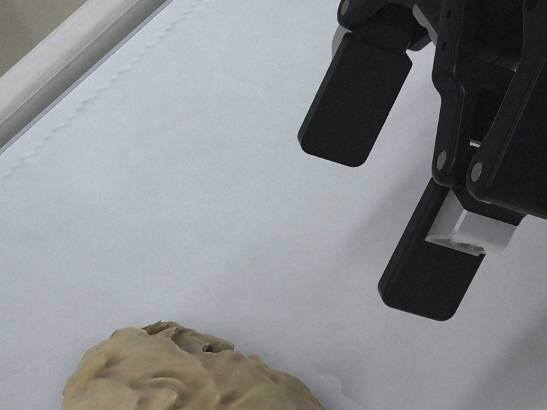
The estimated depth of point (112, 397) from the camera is 0.653 meters.
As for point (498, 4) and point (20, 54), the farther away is point (20, 54).
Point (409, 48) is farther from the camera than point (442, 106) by 0.085 meters.
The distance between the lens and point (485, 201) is 0.541 meters.
